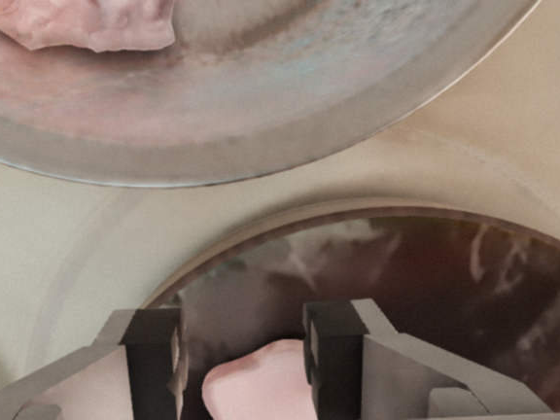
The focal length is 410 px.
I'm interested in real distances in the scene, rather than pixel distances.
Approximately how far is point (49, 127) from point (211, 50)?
0.297 feet

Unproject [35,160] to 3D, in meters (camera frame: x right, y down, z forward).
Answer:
(-0.074, -0.015, 0.119)

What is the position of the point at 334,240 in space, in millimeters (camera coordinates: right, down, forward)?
(22, 13, 172)

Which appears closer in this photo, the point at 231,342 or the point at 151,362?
the point at 151,362

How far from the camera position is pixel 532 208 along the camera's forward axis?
0.218m

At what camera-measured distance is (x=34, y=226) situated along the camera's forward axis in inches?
7.78

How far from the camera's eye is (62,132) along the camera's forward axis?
12.2 cm

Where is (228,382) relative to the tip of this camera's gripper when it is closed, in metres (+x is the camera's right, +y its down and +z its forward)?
(-0.012, 0.042, 0.070)

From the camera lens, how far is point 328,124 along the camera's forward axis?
4.97 inches

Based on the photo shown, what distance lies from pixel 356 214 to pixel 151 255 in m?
0.104

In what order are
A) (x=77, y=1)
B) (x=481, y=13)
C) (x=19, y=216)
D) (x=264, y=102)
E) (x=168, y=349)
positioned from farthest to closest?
(x=19, y=216)
(x=77, y=1)
(x=264, y=102)
(x=481, y=13)
(x=168, y=349)

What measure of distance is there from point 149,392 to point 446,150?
18.3 centimetres

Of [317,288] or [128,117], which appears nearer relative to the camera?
[128,117]

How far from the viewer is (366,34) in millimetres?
158

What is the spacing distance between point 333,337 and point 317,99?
0.084m

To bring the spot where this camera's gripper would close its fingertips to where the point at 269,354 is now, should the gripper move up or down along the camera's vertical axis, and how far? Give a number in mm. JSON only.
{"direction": "down", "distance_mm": 31}

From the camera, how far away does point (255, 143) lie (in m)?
0.126

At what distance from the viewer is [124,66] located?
0.178 meters

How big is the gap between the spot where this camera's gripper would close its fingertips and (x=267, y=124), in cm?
6.5

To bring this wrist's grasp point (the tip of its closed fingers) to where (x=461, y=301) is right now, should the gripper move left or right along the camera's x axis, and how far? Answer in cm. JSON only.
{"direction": "right", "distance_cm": 8.4}

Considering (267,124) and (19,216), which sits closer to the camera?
(267,124)

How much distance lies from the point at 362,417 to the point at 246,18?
17.2 cm

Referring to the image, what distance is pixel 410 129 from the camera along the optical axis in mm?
207

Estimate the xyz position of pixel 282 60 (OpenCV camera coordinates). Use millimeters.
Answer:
(1, -63, 176)

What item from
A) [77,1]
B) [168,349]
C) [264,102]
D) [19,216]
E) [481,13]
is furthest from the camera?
[19,216]

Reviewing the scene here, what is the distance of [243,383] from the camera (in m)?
0.165
